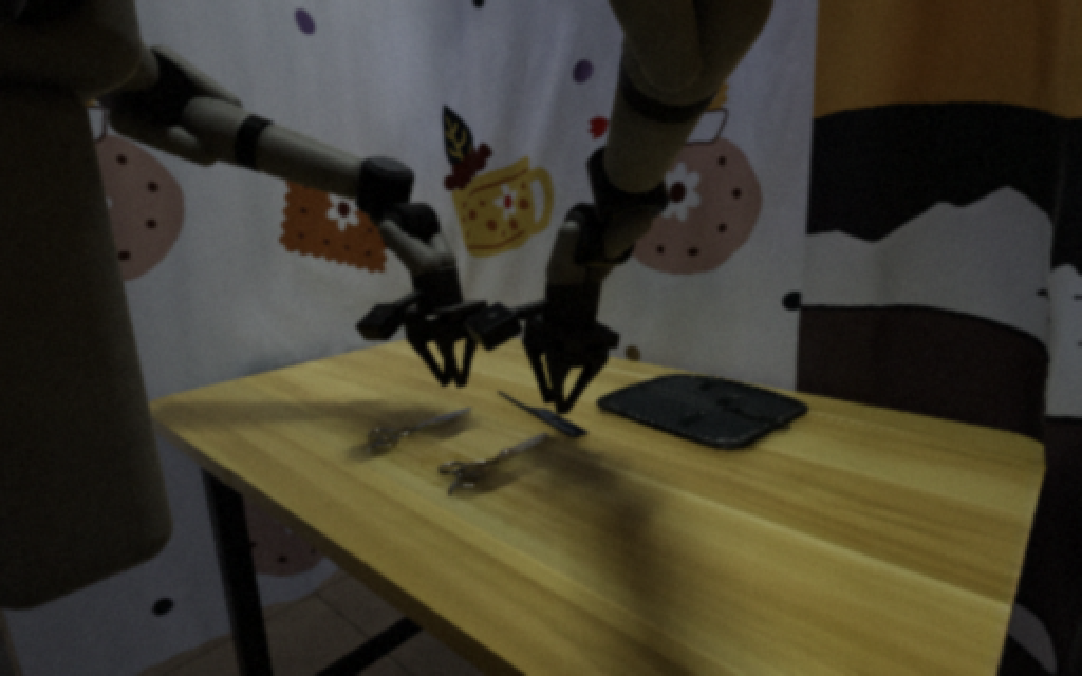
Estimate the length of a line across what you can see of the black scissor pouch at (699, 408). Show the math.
Real span ≈ 22.1 cm
Endpoints: (617, 389), (785, 428)
Apparent span = √((785 − 617)² + (428 − 389)²) = 172 px
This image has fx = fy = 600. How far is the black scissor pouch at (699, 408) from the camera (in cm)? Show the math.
Depth = focal length × real span ÷ apparent span = 600 × 22.1 ÷ 172 = 77.1 cm
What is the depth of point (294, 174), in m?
0.712
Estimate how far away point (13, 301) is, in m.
0.303
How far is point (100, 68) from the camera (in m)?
0.311
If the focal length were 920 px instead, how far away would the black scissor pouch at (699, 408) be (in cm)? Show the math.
Depth = focal length × real span ÷ apparent span = 920 × 22.1 ÷ 172 = 118.2 cm
